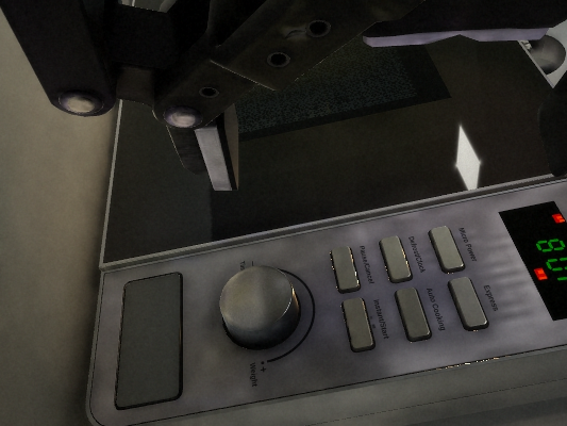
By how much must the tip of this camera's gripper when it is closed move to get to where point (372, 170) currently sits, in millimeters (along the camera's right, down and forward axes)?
(14, -8, 104)

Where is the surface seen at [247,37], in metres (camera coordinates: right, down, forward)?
(-0.005, -0.026, 0.083)

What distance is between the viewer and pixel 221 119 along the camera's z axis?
118 mm

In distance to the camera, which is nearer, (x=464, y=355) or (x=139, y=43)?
(x=139, y=43)

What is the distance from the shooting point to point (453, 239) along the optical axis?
0.241 m

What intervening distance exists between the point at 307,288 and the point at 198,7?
0.486 feet

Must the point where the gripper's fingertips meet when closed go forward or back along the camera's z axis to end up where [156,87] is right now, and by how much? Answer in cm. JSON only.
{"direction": "back", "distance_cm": 6.1}

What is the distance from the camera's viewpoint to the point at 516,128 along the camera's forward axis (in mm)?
274

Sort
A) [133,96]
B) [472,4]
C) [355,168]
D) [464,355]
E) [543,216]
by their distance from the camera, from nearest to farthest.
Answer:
[472,4], [133,96], [464,355], [543,216], [355,168]

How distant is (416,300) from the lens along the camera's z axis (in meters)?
0.222

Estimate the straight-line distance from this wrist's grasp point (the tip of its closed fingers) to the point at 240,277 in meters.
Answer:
0.087

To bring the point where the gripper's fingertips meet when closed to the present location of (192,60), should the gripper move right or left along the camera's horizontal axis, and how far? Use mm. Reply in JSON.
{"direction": "left", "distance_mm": 46}

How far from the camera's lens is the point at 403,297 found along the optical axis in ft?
0.734

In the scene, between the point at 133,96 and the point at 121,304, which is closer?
the point at 133,96

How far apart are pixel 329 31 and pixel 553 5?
0.037 metres

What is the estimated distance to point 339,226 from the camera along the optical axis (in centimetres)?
25.5

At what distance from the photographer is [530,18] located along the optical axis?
0.297ft

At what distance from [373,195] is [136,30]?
0.173m

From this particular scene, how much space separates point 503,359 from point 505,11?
0.150 meters

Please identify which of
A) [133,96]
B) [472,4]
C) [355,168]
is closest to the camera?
[472,4]

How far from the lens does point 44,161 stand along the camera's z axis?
0.249 meters

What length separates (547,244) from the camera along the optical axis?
0.756 feet

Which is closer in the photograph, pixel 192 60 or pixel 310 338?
pixel 192 60

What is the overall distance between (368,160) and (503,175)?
0.063m

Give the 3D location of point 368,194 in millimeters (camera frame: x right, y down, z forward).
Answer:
(40, -9, 262)

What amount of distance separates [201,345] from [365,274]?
75 millimetres

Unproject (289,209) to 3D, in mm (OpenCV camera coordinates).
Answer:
(3, -2, 265)
